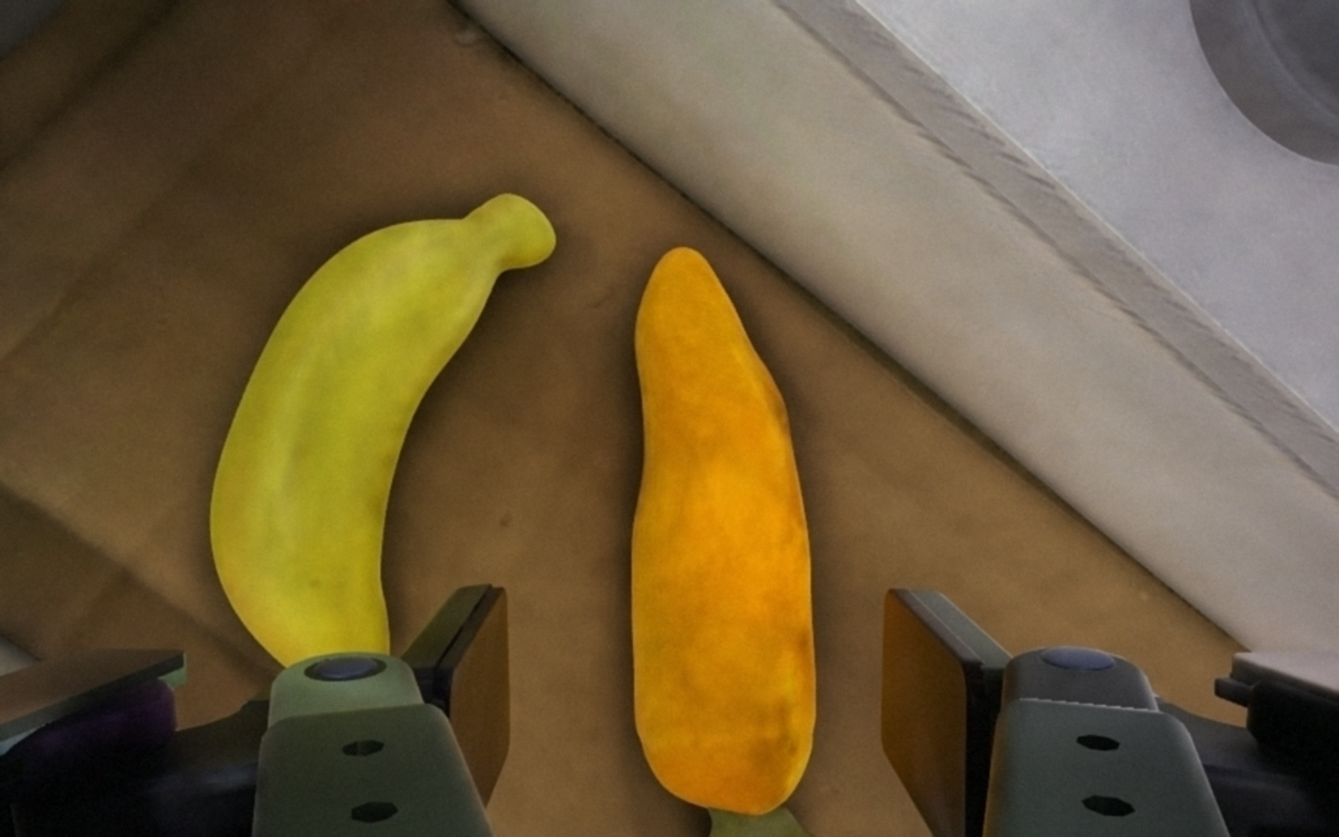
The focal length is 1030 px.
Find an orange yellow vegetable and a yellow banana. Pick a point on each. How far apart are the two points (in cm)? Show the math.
Orange yellow vegetable: pixel (756, 670), depth ≈ 18.0 cm
Yellow banana: pixel (318, 491), depth ≈ 16.9 cm
Gap in the image plane ≈ 8.0 cm
Depth gap = 18.0 - 16.9 = 1.1 cm
Straight-line distance = √(gap in the image plane² + depth gap²) = √(8.0² + 1.1²) = 8.1 cm
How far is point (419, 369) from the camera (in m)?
0.179
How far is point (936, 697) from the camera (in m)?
0.108
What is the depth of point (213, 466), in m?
0.195
